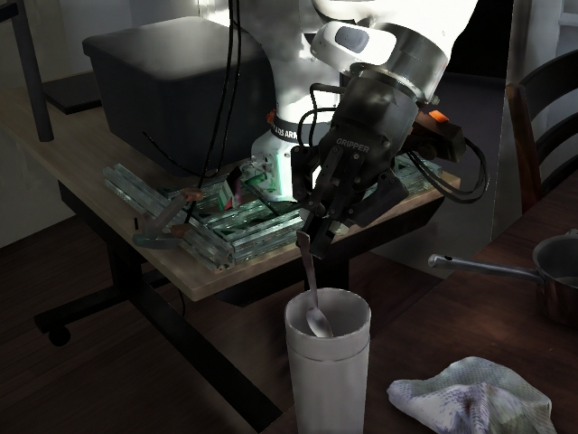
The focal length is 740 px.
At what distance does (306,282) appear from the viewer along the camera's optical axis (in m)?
1.39

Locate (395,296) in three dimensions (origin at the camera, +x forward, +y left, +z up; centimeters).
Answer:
(247.9, -35.4, -26.4)

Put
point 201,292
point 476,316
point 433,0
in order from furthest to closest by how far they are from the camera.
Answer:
point 201,292
point 476,316
point 433,0

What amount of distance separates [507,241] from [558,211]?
157 millimetres

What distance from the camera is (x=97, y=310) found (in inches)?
90.67

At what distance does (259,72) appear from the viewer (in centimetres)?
140.0

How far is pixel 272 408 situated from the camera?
6.033ft

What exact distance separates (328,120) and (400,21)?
54.0cm

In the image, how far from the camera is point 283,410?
201.7 cm

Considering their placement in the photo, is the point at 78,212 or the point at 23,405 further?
the point at 23,405

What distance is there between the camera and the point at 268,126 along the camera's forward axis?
4.867ft

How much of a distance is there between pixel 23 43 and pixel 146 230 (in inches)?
25.93

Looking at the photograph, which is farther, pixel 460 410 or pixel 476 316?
pixel 476 316

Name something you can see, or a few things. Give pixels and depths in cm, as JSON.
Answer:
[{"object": "silver spoon", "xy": [318, 318], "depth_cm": 76.9}, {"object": "metal pot", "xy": [560, 260], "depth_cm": 112.4}]

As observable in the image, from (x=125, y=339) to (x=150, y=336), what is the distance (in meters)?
0.08

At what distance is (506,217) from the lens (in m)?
2.16

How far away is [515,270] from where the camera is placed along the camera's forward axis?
1035mm

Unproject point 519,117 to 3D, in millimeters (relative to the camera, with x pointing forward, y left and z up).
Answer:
(1412, -436, 187)
